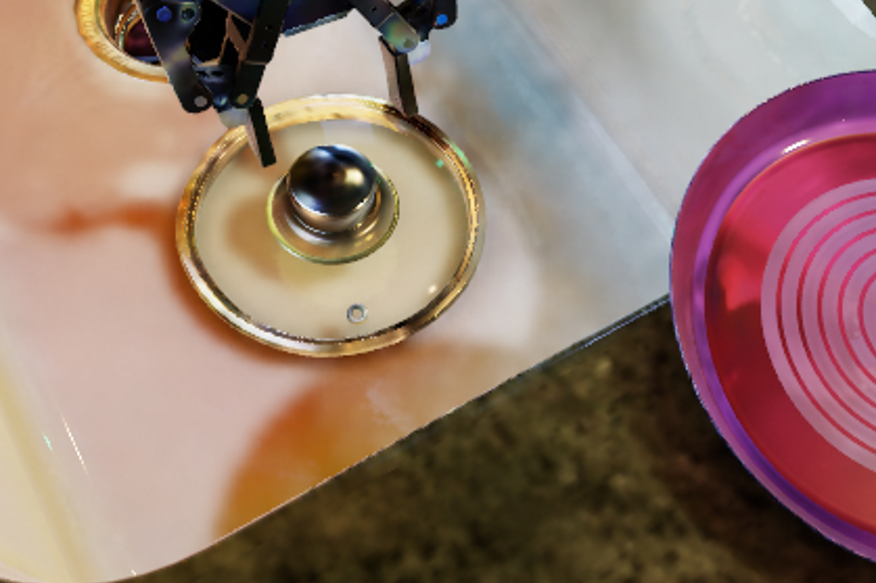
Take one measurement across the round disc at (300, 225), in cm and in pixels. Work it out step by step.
Physical span ≈ 15.7 cm
Opposite edges: (175, 225), (487, 225)
Span in the image = 487 - 175 = 312 px
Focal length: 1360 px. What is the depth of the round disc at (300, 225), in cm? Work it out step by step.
Distance = focal length · physical span / span in the image = 1360 · 15.7 / 312 = 68.4 cm
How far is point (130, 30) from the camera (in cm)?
82.7
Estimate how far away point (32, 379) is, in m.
0.64
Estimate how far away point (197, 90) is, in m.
0.59
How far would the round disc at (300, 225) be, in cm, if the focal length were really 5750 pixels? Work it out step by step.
Distance = focal length · physical span / span in the image = 5750 · 15.7 / 312 = 289.3 cm
